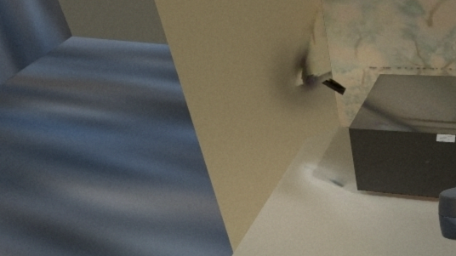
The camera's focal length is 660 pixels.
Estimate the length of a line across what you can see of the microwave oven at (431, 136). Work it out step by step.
Physical size ≈ 43.9 cm
Edges: (430, 197), (434, 75)
Size in pixels = √((434 - 430)² + (197 - 75)²) = 122 px
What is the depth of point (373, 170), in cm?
223.7
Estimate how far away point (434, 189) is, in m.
2.191
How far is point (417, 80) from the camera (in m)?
2.322
